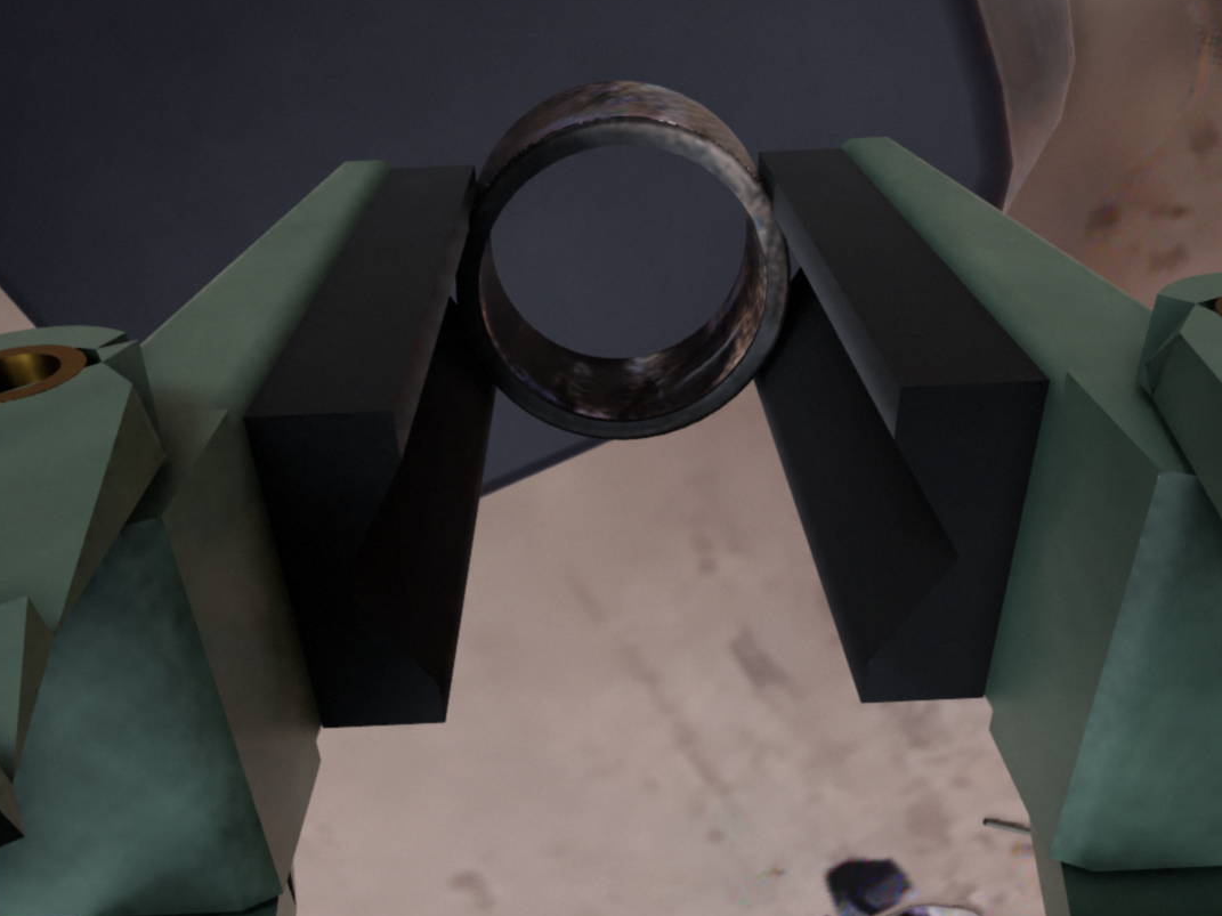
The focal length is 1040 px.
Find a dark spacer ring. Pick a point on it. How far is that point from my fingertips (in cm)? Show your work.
Where the fingertips would meet: at (620, 277), depth ≈ 9.8 cm
Dark spacer ring: at (600, 116), depth ≈ 8.3 cm
Ahead = object depth - fingertip depth = 8.3 - 9.8 = -1.5 cm
Right of the fingertips ≈ -0.2 cm
Down from the fingertips ≈ -0.9 cm
Straight-line distance = sqrt(ahead^2 + right^2 + down^2) = sqrt((-1.5)^2 + (-0.2)^2 + (-0.9)^2) = 1.8 cm
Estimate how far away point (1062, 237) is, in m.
0.46
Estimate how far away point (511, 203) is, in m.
0.22
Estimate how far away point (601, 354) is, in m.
0.24
